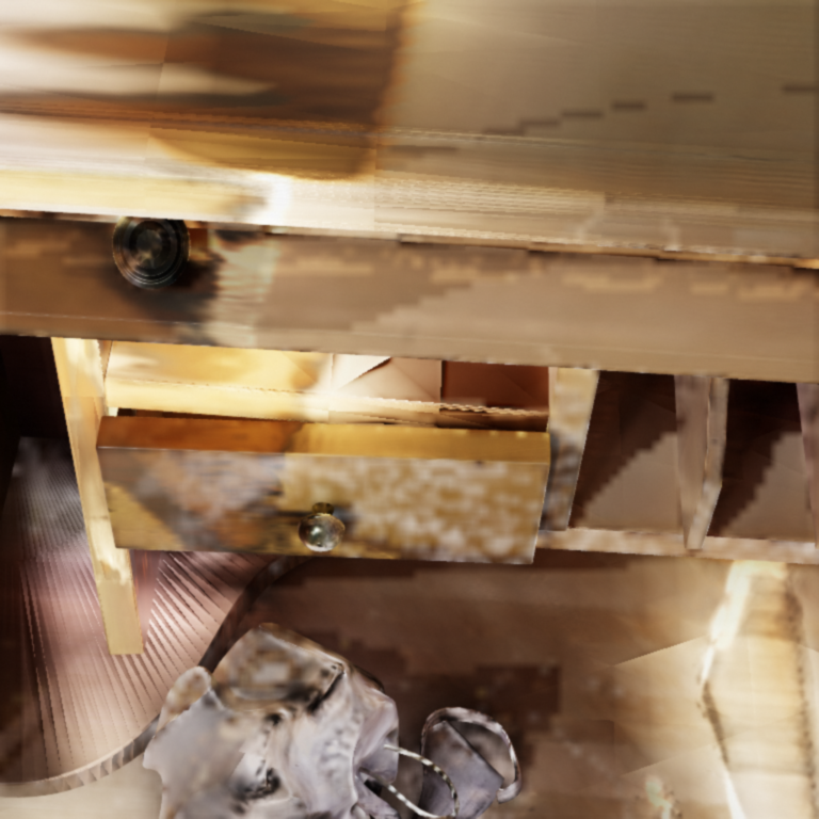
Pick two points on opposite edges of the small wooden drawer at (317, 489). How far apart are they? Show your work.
Real size ≈ 19.8 cm
Edge pixels: (101, 477), (543, 502)
Size in pixels = sqrt((543 - 101)^2 + (502 - 477)^2) = 443 px
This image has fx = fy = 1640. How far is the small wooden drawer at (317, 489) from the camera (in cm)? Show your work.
Depth = focal length * real size / size in pixels = 1640 * 19.8 / 443 = 73.3 cm
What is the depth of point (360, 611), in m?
0.94
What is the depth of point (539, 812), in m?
0.87
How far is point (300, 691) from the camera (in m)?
0.79
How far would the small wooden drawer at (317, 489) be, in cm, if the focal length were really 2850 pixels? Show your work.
Depth = focal length * real size / size in pixels = 2850 * 19.8 / 443 = 127.4 cm
